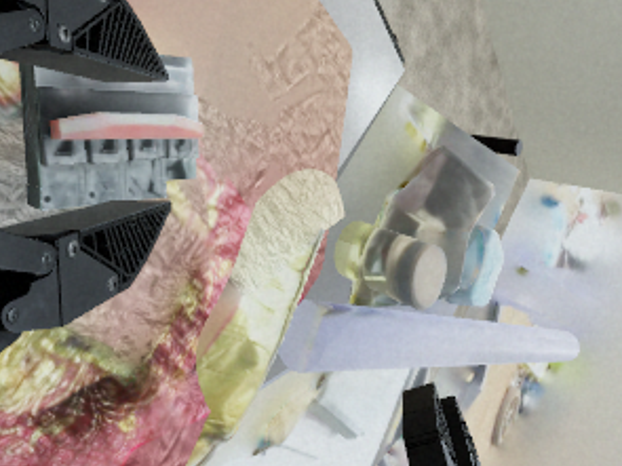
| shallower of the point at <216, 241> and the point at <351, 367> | the point at <216, 241> |
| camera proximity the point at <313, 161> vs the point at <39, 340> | the point at <39, 340> |
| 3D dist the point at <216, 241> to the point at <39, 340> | 157 millimetres |
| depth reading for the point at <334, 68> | 482 millimetres |
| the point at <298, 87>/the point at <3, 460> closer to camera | the point at <3, 460> |
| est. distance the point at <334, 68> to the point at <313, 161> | 103 millimetres |
